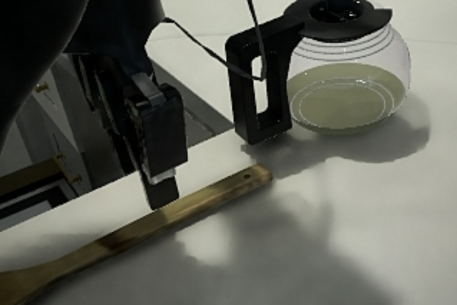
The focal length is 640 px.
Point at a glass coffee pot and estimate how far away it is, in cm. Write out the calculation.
Pixel: (335, 73)
Edges: (227, 75), (409, 54)
Size in the image = sqrt((409 - 227)**2 + (75 - 54)**2) = 183 px
Real size ~ 16.0 cm
Depth = focal length * real size / size in the image = 640 * 16.0 / 183 = 56.0 cm
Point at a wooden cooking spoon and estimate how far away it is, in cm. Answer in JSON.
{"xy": [16, 294], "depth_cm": 43.5}
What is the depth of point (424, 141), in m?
0.56
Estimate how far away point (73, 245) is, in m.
0.48
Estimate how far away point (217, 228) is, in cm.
48.8
